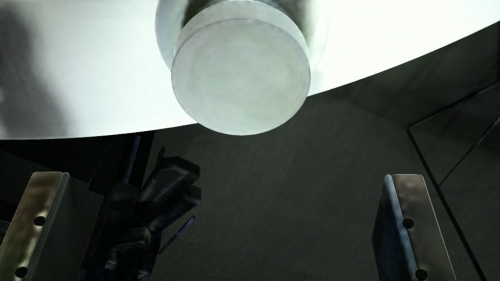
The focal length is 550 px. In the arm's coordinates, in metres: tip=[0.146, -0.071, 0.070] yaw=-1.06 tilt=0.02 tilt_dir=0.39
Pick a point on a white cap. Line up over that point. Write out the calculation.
White cap: at (264, 66)
Spot straight below the gripper: (232, 78)
Error right in the picture ≈ 0.009 m
Error up in the picture ≈ 0.004 m
Picture right, in the arm's axes = (cos(yaw), sin(yaw)) = (cos(-1.06), sin(-1.06)) = (0.489, -0.872)
Picture up, in the arm's axes = (-sin(yaw), cos(yaw)) = (0.872, 0.489)
Move = error right × picture right + error up × picture up = 0.009 × (0.489, -0.872) + 0.004 × (0.872, 0.489) = (0.008, -0.006) m
New position = tip + move = (0.146, -0.071) + (0.008, -0.006) = (0.154, -0.077) m
Distance to move = √(0.008² + (-0.006)²) = 0.010 m
Already lined up (within 0.02 m)? 0.010 < 0.02, so yes
